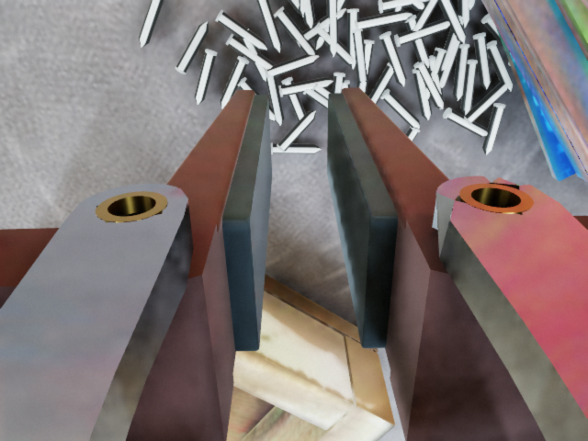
Length of the straight line joining the small white nail at [294, 103] and the point at [276, 354]?
[A] 13.1 centimetres [B] 6.7 centimetres [C] 3.4 centimetres
-> B
Length of the straight line joining the point at [183, 17] and the point at [503, 97]?
[A] 17.6 centimetres [B] 6.0 centimetres [C] 12.3 centimetres [D] 8.6 centimetres
-> D
Length of the straight line joining the point at [559, 381] and the point at [278, 134]?
[A] 7.0 centimetres [B] 11.4 centimetres
-> B
Length of the straight line joining the point at [481, 28] and the point at [132, 2]?
[A] 3.3 centimetres [B] 8.7 centimetres [C] 14.1 centimetres [D] 5.4 centimetres
-> B
what is distance of the small white nail at [294, 103] to the camera
[A] 12.3 centimetres [B] 24.0 centimetres [C] 46.7 centimetres
-> A
What's the camera depth reading for the point at [278, 134]?
[A] 24.5 centimetres [B] 13.0 centimetres
-> B
Distance of the point at [559, 381] from the lens?
[A] 4.2 centimetres [B] 2.3 centimetres
-> B
